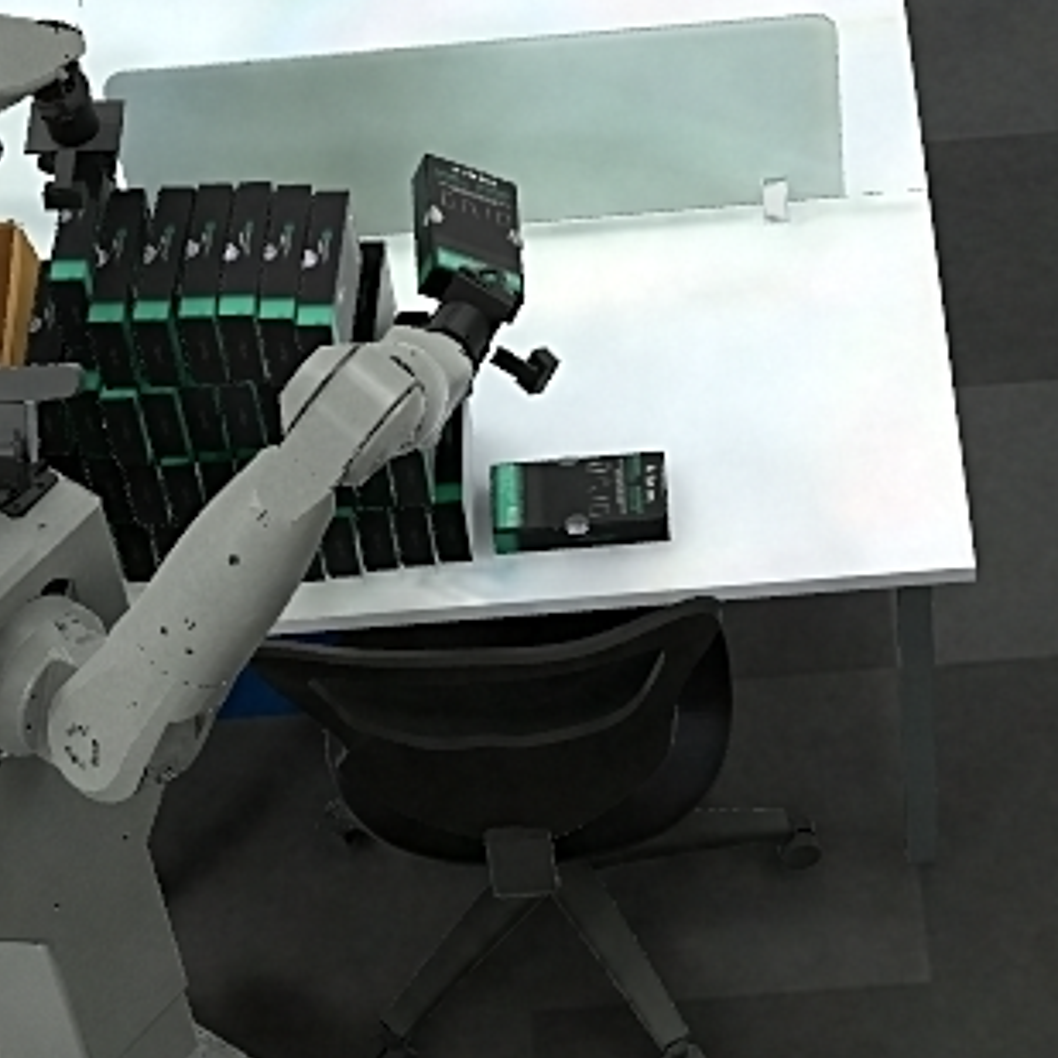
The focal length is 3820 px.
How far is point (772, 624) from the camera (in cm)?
518.3
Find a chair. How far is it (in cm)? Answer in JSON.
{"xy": [570, 772], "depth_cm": 428.1}
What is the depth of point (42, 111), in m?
4.032
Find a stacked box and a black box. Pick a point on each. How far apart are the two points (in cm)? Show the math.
Stacked box: at (320, 326), depth ≈ 401.2 cm
Black box: at (443, 190), depth ≈ 401.6 cm
Difference across the image ≈ 19.4 cm
Depth difference = 401.6 − 401.2 = 0.4 cm
Straight-line distance = √(difference across the image² + depth difference²) = √(19.4² + 0.4²) = 19.4 cm
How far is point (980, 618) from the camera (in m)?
5.164
